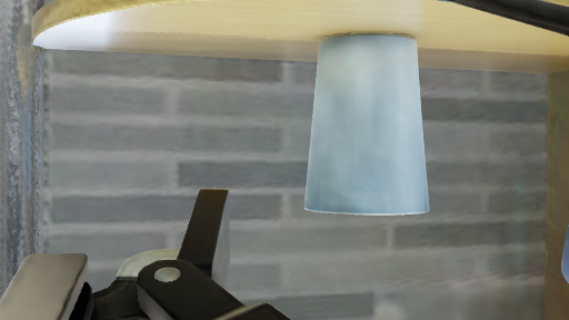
Question: i need the depth for the surface at (x=433, y=288)
Answer: 33.3 cm

Question: How much distance separates the camera from the blue cup at (x=375, y=90)?
Answer: 22.8 cm

Question: Which is nearer to us in this shot, the surface at (x=191, y=3) or the surface at (x=527, y=37)?
Answer: the surface at (x=191, y=3)

